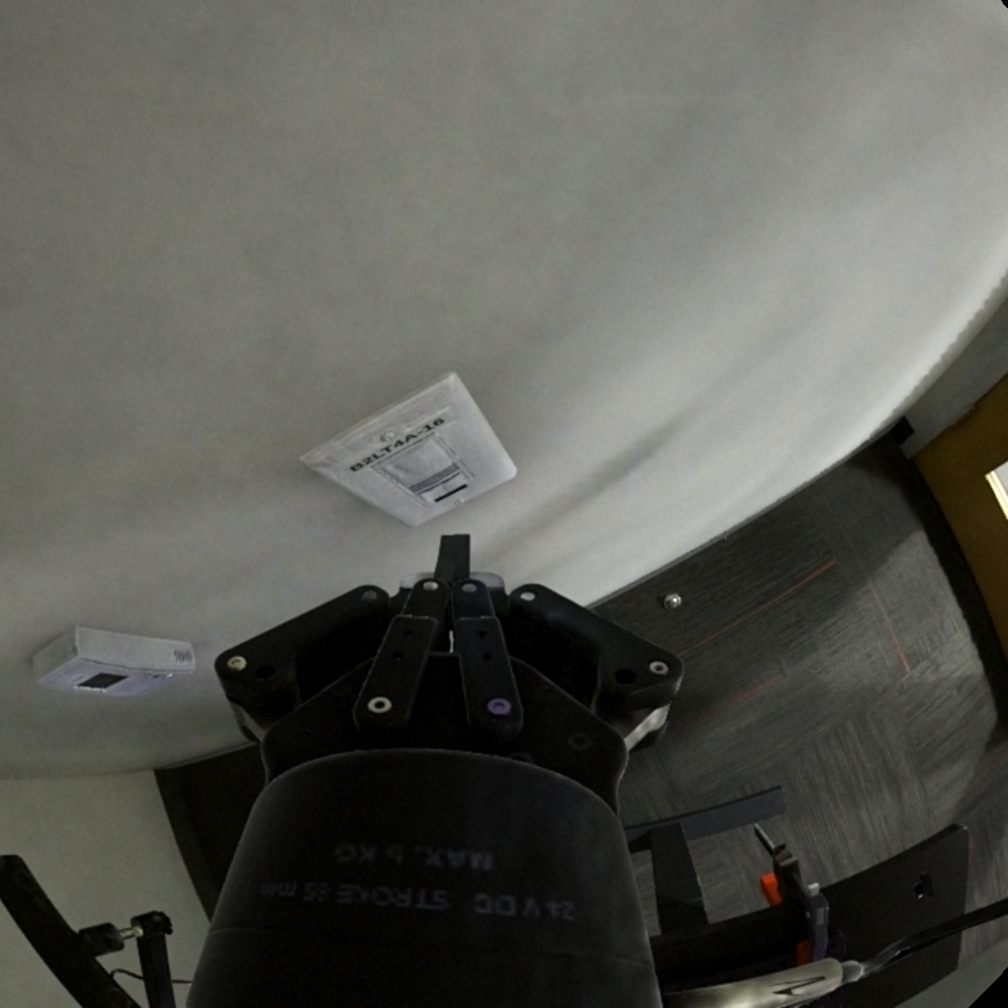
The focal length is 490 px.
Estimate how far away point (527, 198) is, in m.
0.132
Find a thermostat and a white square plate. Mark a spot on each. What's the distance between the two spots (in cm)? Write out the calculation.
Thermostat: at (91, 667), depth ≈ 24.7 cm
White square plate: at (417, 430), depth ≈ 21.0 cm
Difference in the image plane ≈ 27.8 cm
Depth difference = 24.7 − 21.0 = 3.7 cm
Straight-line distance = √(difference in the image plane² + depth difference²) = √(27.8² + 3.7²) = 28.0 cm
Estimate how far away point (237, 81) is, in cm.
7.1
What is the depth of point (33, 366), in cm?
10.1
